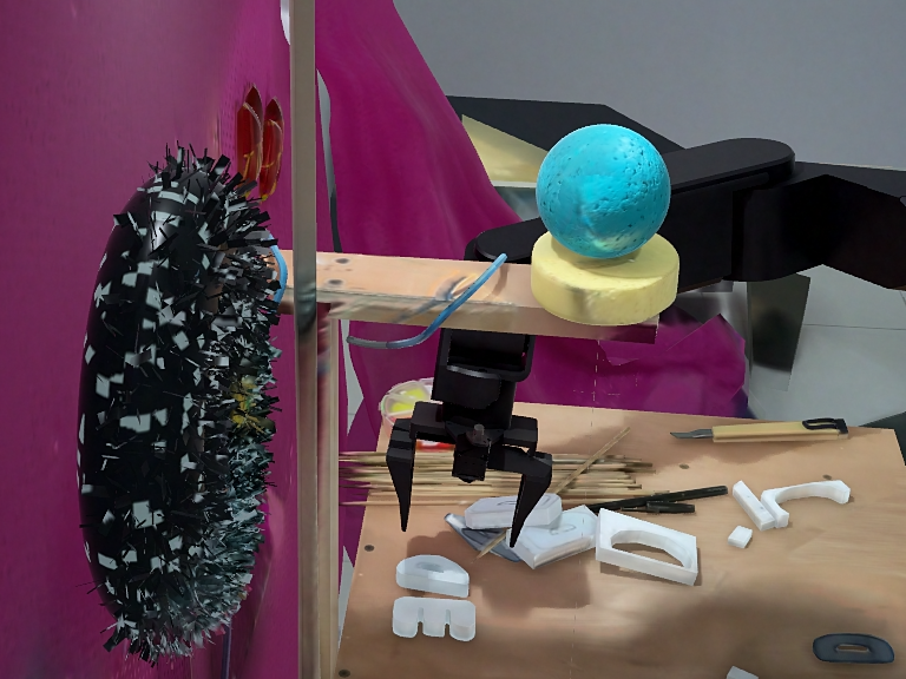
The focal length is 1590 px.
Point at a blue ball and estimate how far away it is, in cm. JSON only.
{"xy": [615, 195], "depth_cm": 102.1}
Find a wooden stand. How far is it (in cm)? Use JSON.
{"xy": [415, 298], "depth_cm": 106.7}
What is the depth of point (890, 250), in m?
1.344
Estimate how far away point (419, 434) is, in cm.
130.5
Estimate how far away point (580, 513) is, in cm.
144.2
